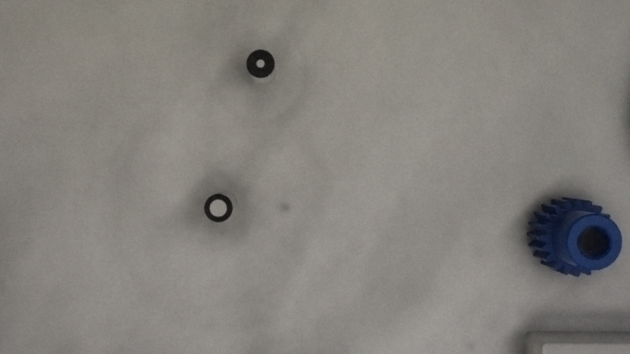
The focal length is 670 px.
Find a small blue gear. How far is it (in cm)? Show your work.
Position in the image: (573, 234)
Endpoints: (533, 230), (622, 245)
Size in pixels = √((622 − 533)² + (245 − 230)²) = 90 px
Real size ≈ 2.5 cm
Distance = focal length × real size / size in pixels = 670 × 2.5 / 90 = 18.6 cm
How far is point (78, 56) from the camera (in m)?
0.20
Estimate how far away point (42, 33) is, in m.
0.20
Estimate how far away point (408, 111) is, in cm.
19.6
